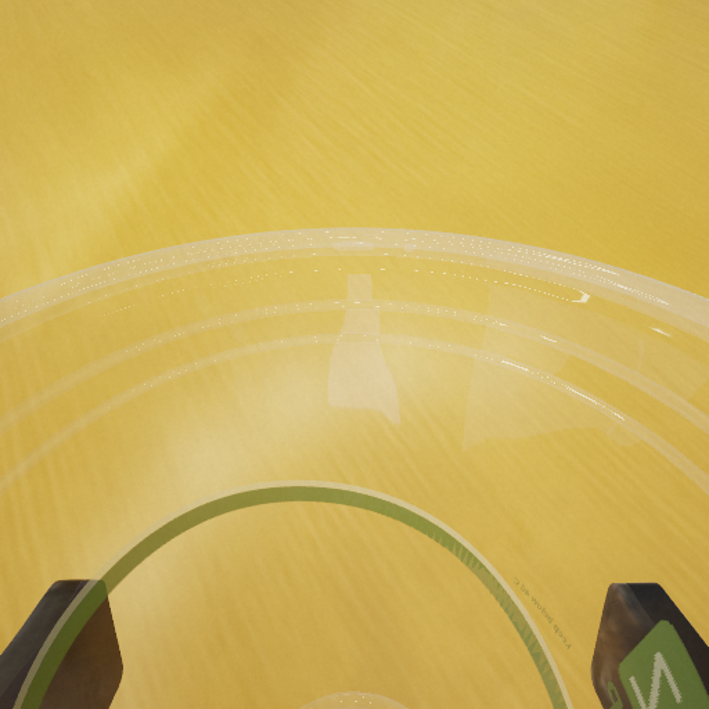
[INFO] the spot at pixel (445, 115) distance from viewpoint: 36.5 cm
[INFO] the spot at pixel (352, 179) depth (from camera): 32.0 cm
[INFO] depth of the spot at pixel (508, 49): 42.9 cm
